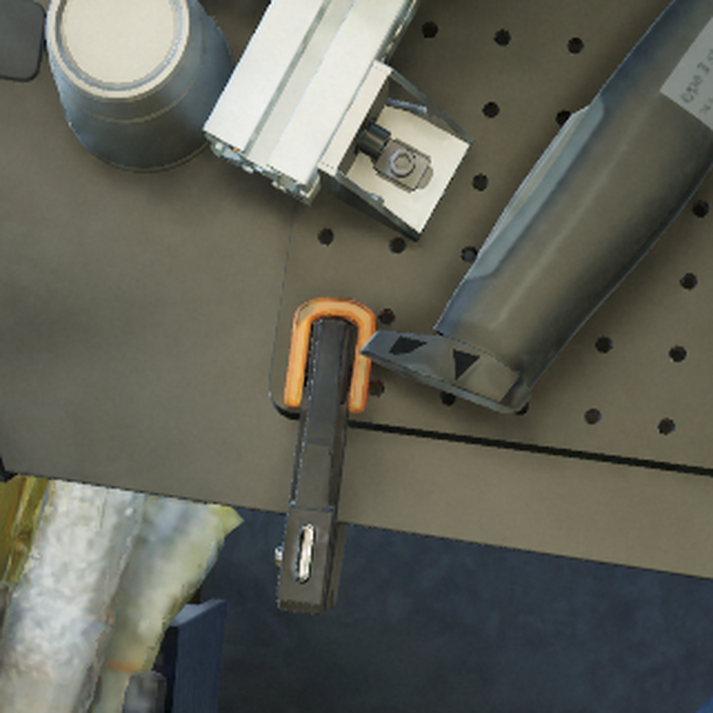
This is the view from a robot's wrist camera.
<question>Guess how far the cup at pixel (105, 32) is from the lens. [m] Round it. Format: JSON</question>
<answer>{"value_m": 0.54}</answer>
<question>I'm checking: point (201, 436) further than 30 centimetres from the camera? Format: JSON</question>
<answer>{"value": true}</answer>
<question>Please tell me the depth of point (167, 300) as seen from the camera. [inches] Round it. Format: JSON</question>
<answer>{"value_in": 24}</answer>
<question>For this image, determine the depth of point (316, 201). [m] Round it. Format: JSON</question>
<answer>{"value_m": 0.59}</answer>
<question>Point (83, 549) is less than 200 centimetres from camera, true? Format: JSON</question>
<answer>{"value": true}</answer>
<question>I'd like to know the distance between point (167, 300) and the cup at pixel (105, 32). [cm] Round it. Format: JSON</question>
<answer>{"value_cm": 10}</answer>
